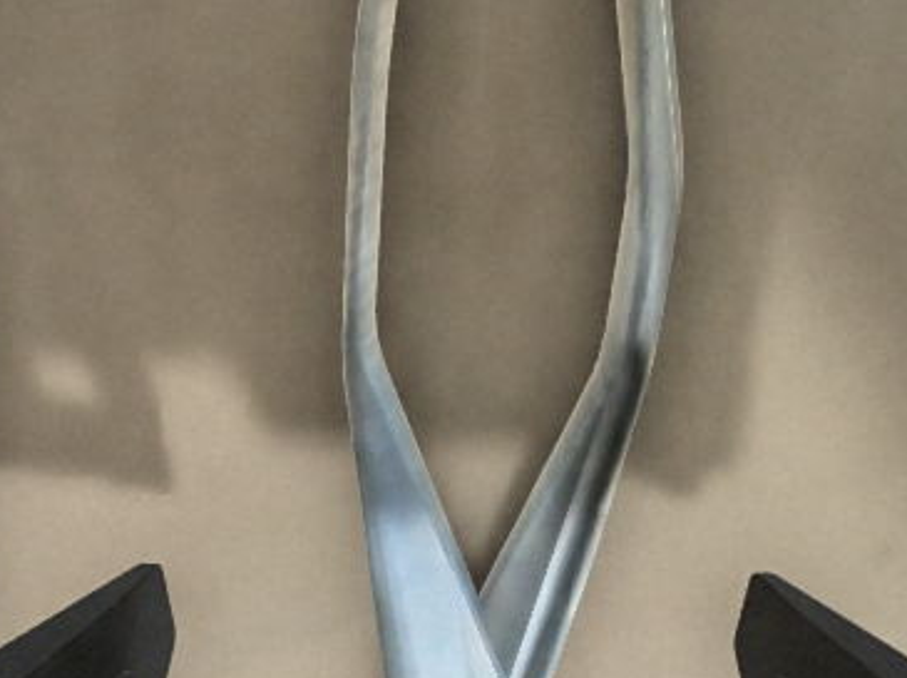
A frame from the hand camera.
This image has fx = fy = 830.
<question>left or right of the jaws: the surface at (669, 152)</question>
<answer>right</answer>
<question>Before grasping, in my camera's picture, do I need to go up or down to point straight at the surface at (669, 152)?</question>
<answer>up</answer>
